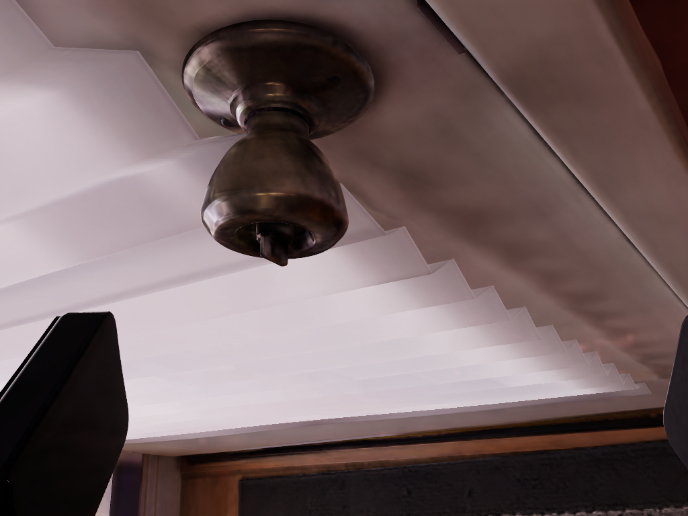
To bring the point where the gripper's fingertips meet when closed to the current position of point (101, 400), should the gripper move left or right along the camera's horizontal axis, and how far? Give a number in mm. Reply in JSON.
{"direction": "left", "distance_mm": 41}

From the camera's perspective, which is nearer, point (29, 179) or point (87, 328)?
point (87, 328)

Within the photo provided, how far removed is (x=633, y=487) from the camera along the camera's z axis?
38.32 inches

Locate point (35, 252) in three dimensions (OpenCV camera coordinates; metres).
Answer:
(-0.150, -0.002, 0.360)

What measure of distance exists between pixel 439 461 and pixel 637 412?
31.9 cm

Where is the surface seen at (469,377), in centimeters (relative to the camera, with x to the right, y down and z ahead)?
(10.7, 10.2, 63.1)

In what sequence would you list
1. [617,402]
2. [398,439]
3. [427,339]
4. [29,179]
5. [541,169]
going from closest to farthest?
[29,179], [541,169], [427,339], [617,402], [398,439]

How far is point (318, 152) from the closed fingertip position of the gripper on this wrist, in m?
0.12

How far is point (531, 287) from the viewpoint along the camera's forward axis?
47.5 centimetres

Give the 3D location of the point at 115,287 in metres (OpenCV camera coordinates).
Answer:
(-0.131, 0.017, 0.422)

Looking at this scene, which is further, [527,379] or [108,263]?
[527,379]

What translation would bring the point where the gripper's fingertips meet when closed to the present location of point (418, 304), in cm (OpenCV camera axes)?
(3.5, 1.5, 30.6)

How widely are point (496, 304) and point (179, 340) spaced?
0.22m

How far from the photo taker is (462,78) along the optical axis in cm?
25.7

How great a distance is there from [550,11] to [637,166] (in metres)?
0.10

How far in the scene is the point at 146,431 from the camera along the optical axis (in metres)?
1.00

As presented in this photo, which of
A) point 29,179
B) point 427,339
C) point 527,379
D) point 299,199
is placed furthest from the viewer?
point 527,379

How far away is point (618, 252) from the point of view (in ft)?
1.38

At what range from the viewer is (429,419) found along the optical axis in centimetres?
100.6

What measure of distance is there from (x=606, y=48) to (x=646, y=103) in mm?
37

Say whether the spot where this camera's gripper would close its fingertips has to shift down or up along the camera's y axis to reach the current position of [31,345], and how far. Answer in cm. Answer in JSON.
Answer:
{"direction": "down", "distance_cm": 5.1}

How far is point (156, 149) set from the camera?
0.25 m

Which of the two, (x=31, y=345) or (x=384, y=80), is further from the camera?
(x=31, y=345)

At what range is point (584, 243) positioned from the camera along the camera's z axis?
0.41 metres

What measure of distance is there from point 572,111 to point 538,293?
0.26 m

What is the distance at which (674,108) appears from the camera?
0.26m

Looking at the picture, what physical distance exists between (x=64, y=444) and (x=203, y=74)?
6.92 inches
